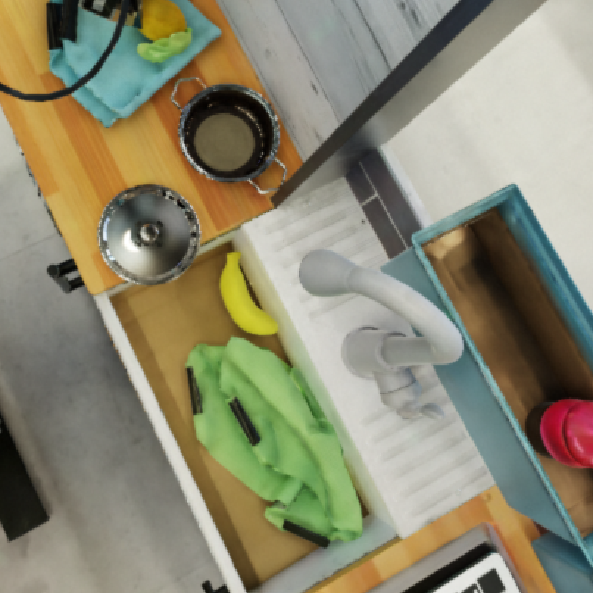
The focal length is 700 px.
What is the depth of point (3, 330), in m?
1.19
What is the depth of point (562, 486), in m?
0.55
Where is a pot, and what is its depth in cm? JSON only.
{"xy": [231, 116], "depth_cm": 70.2}
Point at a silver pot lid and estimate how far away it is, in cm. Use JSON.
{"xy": [149, 218], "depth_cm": 67.0}
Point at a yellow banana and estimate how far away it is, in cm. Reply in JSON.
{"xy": [244, 320], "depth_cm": 73.2}
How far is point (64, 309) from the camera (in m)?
1.21
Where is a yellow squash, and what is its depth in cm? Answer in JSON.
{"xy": [155, 8], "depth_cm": 66.7}
